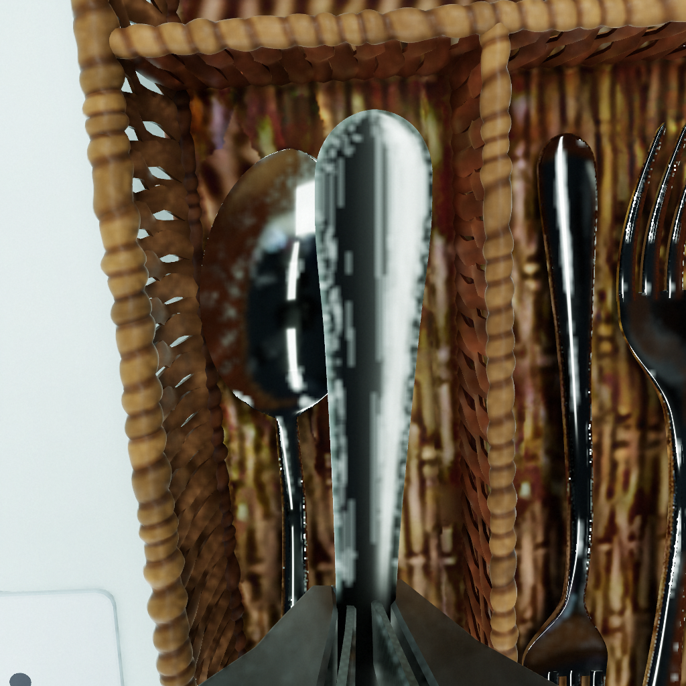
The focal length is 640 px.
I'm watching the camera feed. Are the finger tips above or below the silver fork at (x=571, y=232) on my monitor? The finger tips appear below the silver fork at (x=571, y=232) in the photo.
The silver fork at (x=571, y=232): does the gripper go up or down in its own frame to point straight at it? Move the gripper up.
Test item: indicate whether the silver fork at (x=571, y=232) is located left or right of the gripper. From what I can see, right.
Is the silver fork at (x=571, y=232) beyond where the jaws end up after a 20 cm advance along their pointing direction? No.
